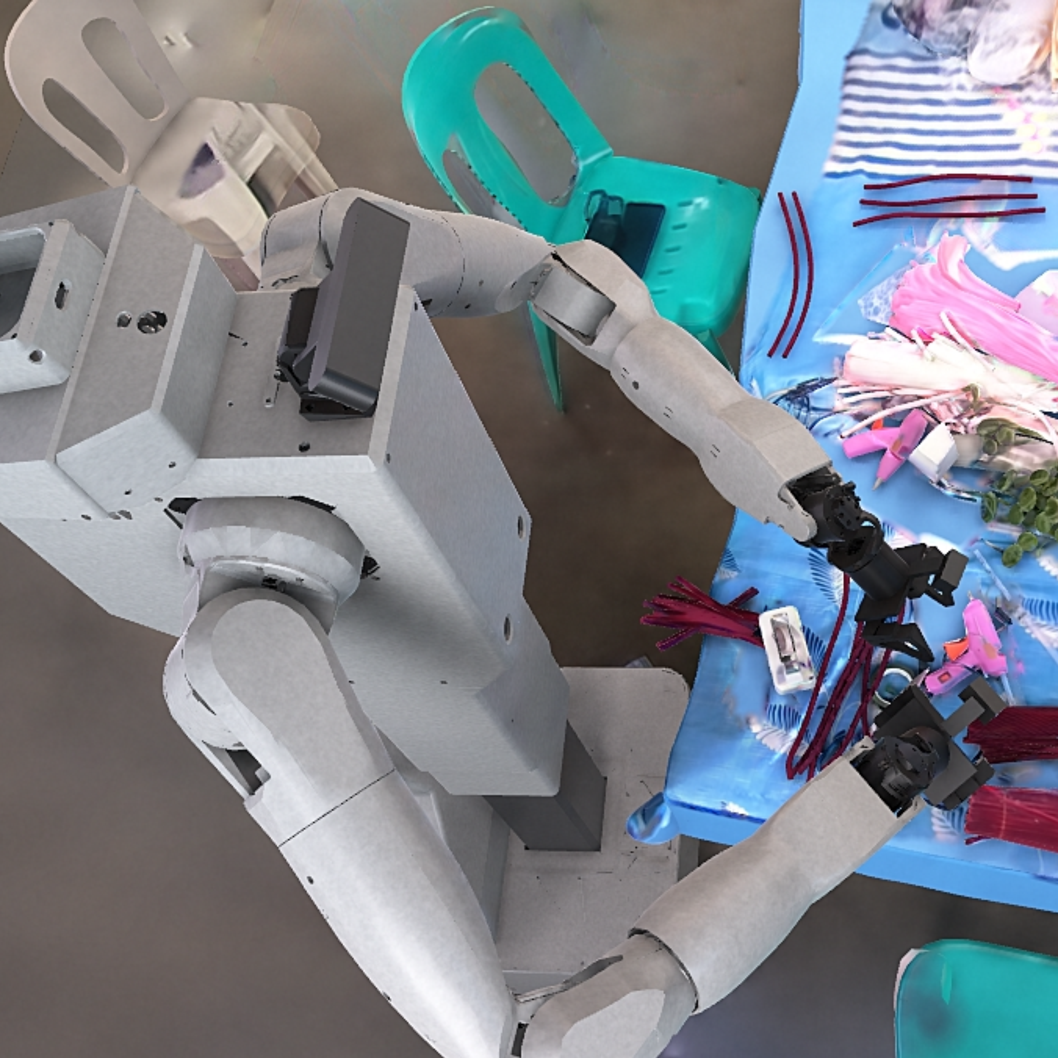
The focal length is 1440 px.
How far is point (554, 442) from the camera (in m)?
2.91
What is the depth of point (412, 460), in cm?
121.8
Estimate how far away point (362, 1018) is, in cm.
243.6
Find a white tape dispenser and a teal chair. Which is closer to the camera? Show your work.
White tape dispenser: pixel (794, 650), depth: about 183.1 cm
Teal chair: pixel (716, 259), depth: about 255.7 cm
Compare the depths: 183.1 < 255.7
Closer: white tape dispenser
